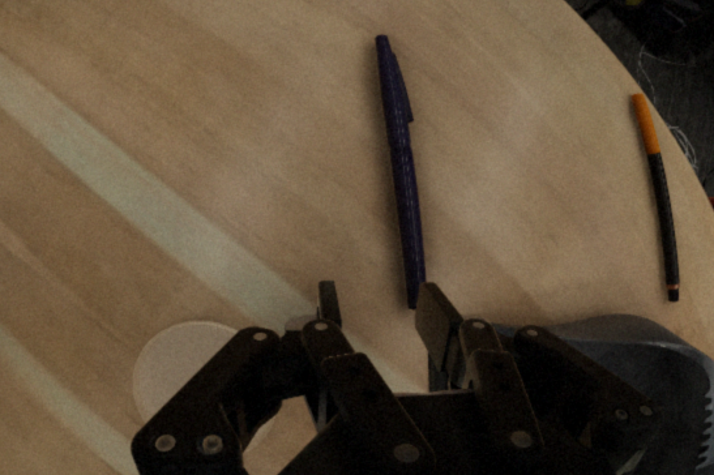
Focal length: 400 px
**Question:** How far are the fingers' ends from the dark marker at (406,214) in cm? Round it. Don't use digits.
**Answer:** Five centimetres.

**Question:** What's the remaining forward stroke to point (216,231) in cm? Round it. Don't use digits.
**Answer:** Three centimetres.

**Question:** Which way should I jog the tool to line it up with point (216,231), left or right?
**Answer:** Left.

**Question:** how much the gripper must go left-right, up-down and front-back for touching point (260,46) in cm? Round it. Don't use digits.
**Answer:** Five centimetres to the left, twelve centimetres up, six centimetres forward.

